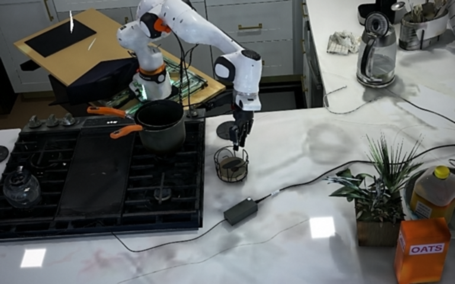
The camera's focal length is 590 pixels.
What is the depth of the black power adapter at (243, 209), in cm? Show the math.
Physical span ≈ 11.5 cm
Opposite edges: (226, 220), (255, 202)
Span in the image = √((255 - 226)² + (220 - 202)²) = 34 px
Distance = focal length · physical span / span in the image = 590 · 11.5 / 34 = 199.6 cm
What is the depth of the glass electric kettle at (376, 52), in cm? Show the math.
Physical span ≈ 29.8 cm
Opposite edges: (373, 83), (382, 13)
Span in the image = √((382 - 373)² + (83 - 13)²) = 71 px
Distance = focal length · physical span / span in the image = 590 · 29.8 / 71 = 247.6 cm
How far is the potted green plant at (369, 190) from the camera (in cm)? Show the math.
Physical span ≈ 23.3 cm
Opposite edges: (327, 176), (401, 201)
Span in the image = √((401 - 327)² + (201 - 176)²) = 78 px
Distance = focal length · physical span / span in the image = 590 · 23.3 / 78 = 176.2 cm
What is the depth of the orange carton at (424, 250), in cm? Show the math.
Physical span ≈ 13.6 cm
Opposite edges: (396, 246), (446, 254)
Span in the image = √((446 - 396)² + (254 - 246)²) = 51 px
Distance = focal length · physical span / span in the image = 590 · 13.6 / 51 = 157.3 cm
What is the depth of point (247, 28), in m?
3.66
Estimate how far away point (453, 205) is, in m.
1.81
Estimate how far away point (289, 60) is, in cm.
385.8
